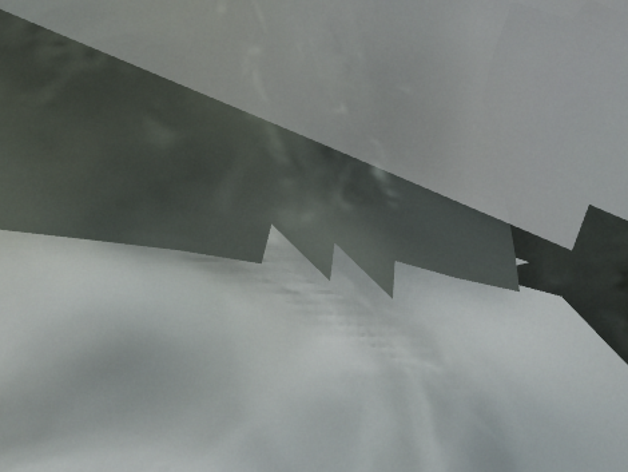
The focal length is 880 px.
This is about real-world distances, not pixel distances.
The distance of pixel x=158, y=294 from pixel x=225, y=114 is about 0.043 m.
Measured from the camera, pixel x=143, y=209 is 0.175 m away.
Measured from the camera, pixel x=225, y=114 is 0.186 m away.
A straight line from pixel x=68, y=284 to pixel x=143, y=209 would be 0.020 m long.
